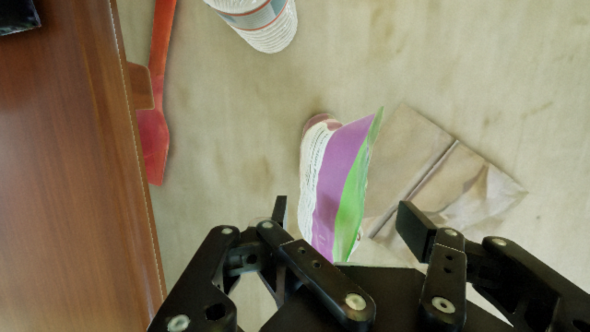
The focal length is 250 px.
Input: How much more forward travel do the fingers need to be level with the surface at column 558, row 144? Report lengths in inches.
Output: about 5.2 in
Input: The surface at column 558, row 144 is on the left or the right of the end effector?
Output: right
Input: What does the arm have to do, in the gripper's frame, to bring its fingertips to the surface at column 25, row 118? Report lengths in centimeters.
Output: left by 21.4 cm, then up by 6.0 cm, then forward by 0.6 cm
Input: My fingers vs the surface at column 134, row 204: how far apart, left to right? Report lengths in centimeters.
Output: left by 15.3 cm
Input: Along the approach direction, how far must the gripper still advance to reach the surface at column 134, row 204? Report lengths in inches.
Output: about 0.4 in
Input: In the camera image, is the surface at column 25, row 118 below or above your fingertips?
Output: above
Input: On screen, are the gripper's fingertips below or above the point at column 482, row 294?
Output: above
